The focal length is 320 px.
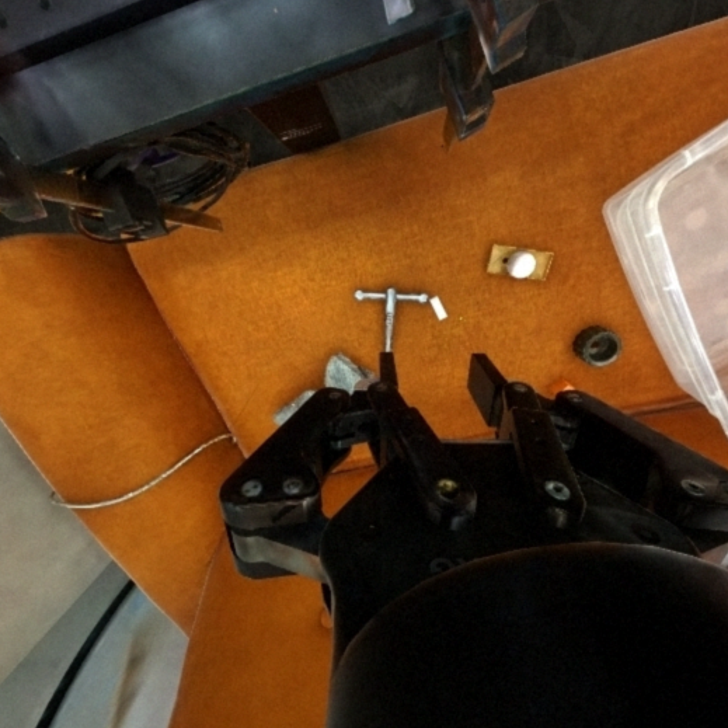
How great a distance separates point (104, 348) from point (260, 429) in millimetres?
270

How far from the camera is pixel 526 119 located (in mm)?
405

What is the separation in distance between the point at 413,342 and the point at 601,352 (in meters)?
0.298

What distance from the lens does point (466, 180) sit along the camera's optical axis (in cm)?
42.7

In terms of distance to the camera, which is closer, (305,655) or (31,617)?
(305,655)

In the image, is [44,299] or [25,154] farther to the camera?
[44,299]

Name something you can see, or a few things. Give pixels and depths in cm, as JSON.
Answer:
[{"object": "black ridged cylinder", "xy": [602, 351], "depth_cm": 48.5}]

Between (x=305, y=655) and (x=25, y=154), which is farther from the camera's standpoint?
(x=305, y=655)

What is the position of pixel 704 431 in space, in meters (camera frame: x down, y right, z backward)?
(0.102, 0.541, -0.480)

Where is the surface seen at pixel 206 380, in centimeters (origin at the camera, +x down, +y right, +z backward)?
(2.4, -27.7, -58.9)

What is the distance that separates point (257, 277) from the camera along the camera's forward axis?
49.9 centimetres

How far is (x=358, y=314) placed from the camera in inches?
20.05

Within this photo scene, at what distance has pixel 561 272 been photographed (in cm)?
45.4

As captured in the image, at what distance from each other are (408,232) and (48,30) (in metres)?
0.374

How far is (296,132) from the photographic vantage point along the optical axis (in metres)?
0.410

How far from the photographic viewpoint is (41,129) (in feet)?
0.613

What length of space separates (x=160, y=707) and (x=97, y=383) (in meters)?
0.627

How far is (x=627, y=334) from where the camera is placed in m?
0.481
